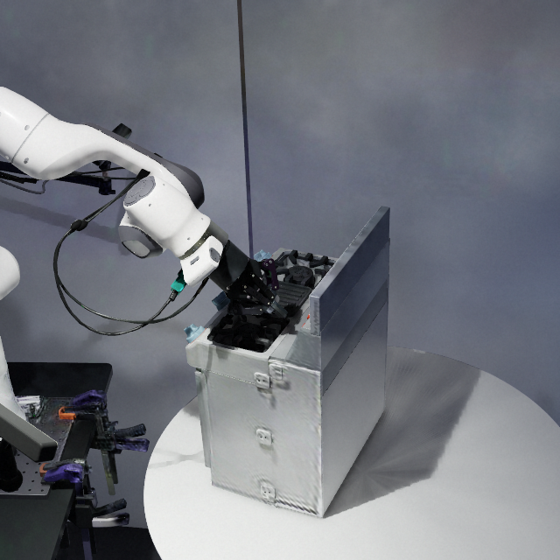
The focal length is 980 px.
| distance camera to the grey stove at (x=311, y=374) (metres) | 1.74 |
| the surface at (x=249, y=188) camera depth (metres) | 2.57 |
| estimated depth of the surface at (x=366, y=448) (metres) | 2.10 |
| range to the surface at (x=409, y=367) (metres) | 2.33 |
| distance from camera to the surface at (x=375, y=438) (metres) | 2.12 |
